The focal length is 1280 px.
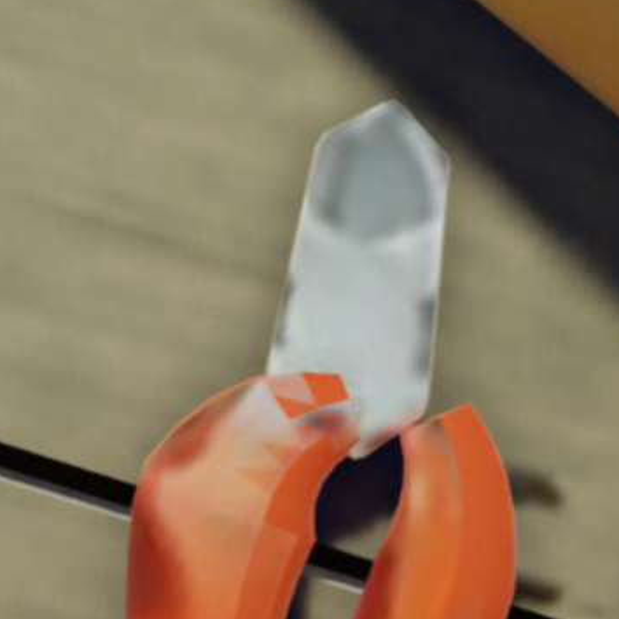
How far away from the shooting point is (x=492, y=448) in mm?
170

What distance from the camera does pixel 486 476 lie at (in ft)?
0.549

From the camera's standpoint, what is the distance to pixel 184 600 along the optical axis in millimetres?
159

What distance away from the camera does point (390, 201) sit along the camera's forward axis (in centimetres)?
17.1

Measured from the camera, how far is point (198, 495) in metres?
0.159

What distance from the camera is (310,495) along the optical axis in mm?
167

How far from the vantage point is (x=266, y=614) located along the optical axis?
162 millimetres

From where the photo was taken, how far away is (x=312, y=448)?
164 mm
